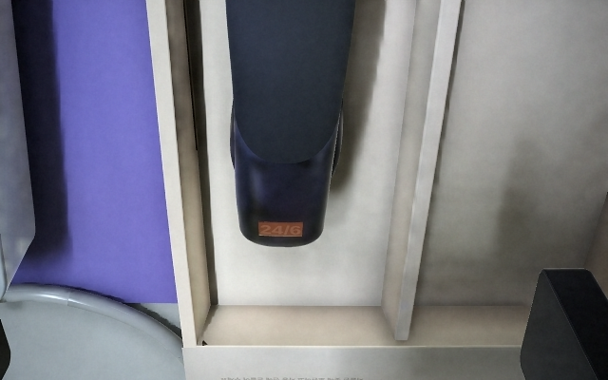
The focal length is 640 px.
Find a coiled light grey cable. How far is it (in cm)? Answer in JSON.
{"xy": [84, 303], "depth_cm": 28.8}
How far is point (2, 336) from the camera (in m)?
0.10
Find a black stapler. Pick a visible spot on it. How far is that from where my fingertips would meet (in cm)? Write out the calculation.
Where the fingertips would meet: at (269, 259), depth ≈ 11.5 cm
Black stapler: at (275, 168), depth ≈ 19.0 cm
Ahead = object depth - fingertip depth = 19.0 - 11.5 = 7.5 cm
Right of the fingertips ≈ -0.2 cm
Down from the fingertips ≈ -1.9 cm
Distance = sqrt(ahead^2 + right^2 + down^2) = sqrt(7.5^2 + (-0.2)^2 + (-1.9)^2) = 7.7 cm
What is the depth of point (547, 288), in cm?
9.6
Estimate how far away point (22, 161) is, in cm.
24.4
